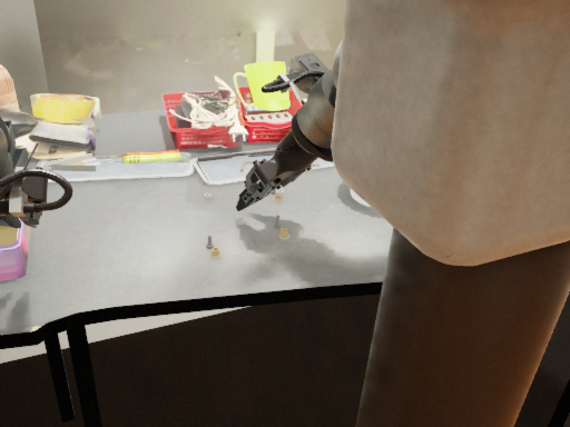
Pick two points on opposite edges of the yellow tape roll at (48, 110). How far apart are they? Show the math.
Actual size ≈ 11.6 cm
Edge pixels: (32, 105), (99, 107)
Apparent size = sqrt((99 - 32)^2 + (107 - 105)^2) = 67 px
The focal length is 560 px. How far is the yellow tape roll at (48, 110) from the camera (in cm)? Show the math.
Depth = focal length * actual size / apparent size = 560 * 11.6 / 67 = 97.0 cm
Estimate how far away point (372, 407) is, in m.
0.47
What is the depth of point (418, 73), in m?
0.28
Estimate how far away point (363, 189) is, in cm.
34.7
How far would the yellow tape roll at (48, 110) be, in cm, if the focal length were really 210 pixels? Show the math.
Depth = focal length * actual size / apparent size = 210 * 11.6 / 67 = 36.4 cm
